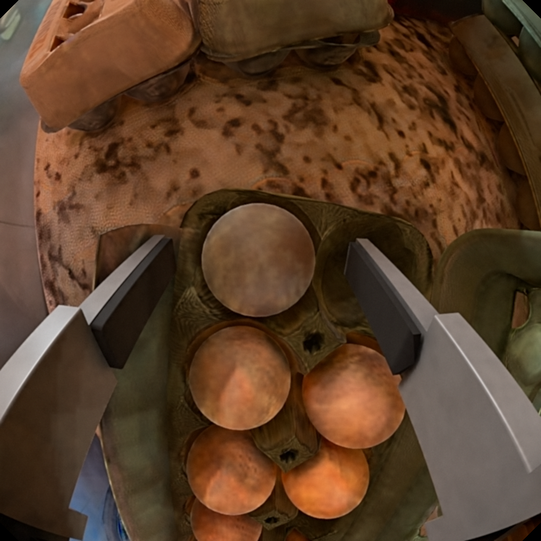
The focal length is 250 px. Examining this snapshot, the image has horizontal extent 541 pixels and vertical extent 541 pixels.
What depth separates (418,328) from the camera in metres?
0.04

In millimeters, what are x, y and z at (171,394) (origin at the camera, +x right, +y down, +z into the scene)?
(-42, 53, 95)

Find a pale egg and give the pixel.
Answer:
(280, 268)

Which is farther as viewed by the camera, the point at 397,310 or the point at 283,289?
the point at 283,289

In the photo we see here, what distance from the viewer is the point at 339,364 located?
90 mm

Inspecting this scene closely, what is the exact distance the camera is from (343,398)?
3.05 inches

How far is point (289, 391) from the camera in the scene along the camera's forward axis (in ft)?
0.35

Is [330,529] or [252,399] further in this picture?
[330,529]

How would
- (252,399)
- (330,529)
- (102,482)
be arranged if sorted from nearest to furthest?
(252,399), (330,529), (102,482)

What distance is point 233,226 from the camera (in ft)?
0.24

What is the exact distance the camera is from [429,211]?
13.4 centimetres

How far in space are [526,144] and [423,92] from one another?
3.41 inches

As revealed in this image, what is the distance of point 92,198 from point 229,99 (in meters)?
0.10

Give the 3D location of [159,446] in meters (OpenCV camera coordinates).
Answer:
(-0.051, 0.081, 0.090)

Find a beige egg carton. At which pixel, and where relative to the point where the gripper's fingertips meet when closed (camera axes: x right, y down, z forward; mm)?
(98, 81), offset (-84, -91, 0)

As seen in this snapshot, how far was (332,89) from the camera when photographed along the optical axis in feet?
0.43

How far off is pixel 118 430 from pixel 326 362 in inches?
3.44

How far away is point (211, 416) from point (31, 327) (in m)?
0.98

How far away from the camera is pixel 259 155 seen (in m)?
0.13
